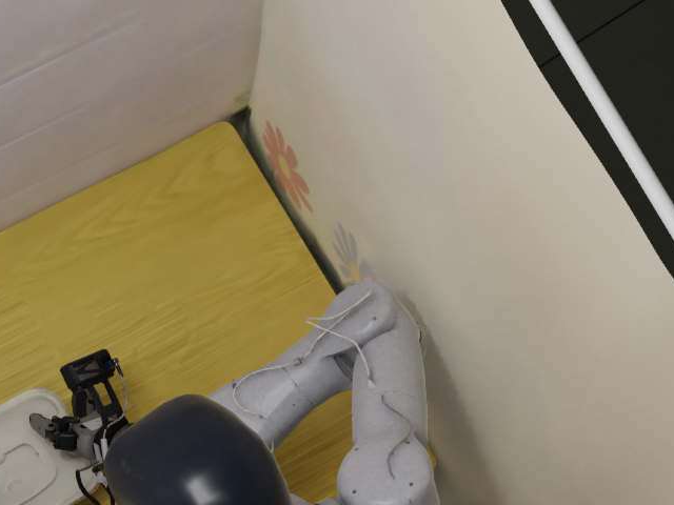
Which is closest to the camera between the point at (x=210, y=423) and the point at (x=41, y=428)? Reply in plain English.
Of the point at (x=210, y=423) and the point at (x=41, y=428), the camera is closer to the point at (x=210, y=423).
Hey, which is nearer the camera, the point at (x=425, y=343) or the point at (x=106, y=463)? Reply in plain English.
Weighing the point at (x=425, y=343) against the point at (x=106, y=463) for camera distance, the nearer is the point at (x=106, y=463).
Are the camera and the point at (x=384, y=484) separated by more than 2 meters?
yes
